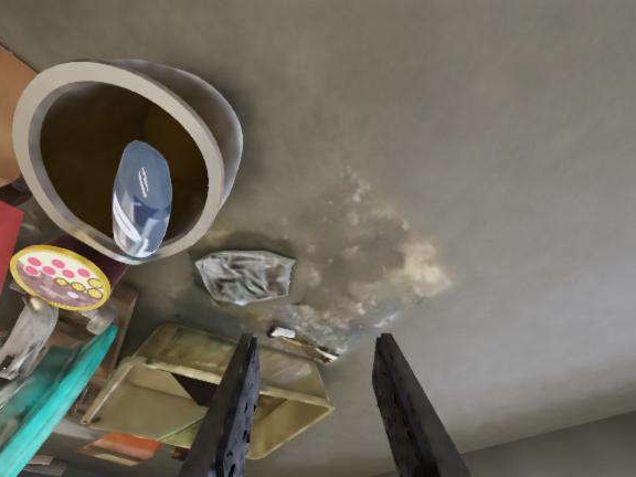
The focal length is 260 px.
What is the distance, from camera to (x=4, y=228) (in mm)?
430

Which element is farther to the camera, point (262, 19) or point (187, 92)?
point (262, 19)

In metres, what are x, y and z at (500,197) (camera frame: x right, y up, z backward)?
(0.421, 0.097, -0.621)

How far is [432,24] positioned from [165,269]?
0.791m

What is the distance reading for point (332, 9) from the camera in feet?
1.347

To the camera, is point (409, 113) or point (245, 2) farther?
point (409, 113)

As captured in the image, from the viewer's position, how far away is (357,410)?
48.36 inches

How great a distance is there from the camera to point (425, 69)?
1.527 ft

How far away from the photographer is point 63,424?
120.1 cm

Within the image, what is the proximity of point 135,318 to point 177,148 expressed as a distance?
62.5cm

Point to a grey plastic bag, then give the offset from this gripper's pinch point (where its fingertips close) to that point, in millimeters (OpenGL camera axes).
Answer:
[263,274], offset (-147, -45, -571)

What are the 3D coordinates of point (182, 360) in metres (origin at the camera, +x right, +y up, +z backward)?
(-0.395, -0.352, -0.730)

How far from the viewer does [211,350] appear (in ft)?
2.632

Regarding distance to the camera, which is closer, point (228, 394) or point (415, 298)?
point (228, 394)

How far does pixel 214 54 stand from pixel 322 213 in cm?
36.6

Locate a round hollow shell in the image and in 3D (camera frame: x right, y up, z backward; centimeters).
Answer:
(88, 134), at (-34.7, 15.8, -37.3)

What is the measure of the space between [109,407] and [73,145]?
1041 millimetres

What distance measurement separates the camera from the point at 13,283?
1.660 feet

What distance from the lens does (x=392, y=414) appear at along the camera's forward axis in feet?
0.269
